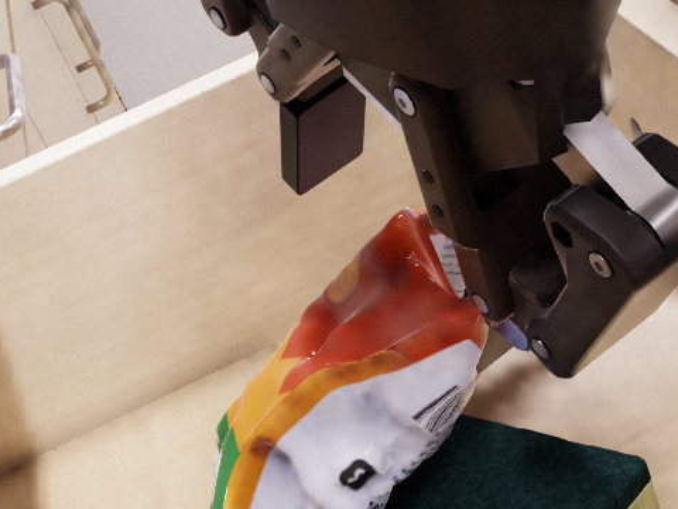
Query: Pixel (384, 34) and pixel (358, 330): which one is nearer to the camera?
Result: Closer: pixel (384, 34)
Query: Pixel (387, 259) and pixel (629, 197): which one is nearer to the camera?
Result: Closer: pixel (629, 197)
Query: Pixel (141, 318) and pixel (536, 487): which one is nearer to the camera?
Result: Closer: pixel (536, 487)
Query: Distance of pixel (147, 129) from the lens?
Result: I'd estimate 47.8cm.
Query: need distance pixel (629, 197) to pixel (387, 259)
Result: The distance is about 9.7cm.
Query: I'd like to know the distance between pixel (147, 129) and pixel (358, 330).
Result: The distance is about 13.9cm.
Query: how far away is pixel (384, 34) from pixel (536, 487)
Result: ~15.5cm
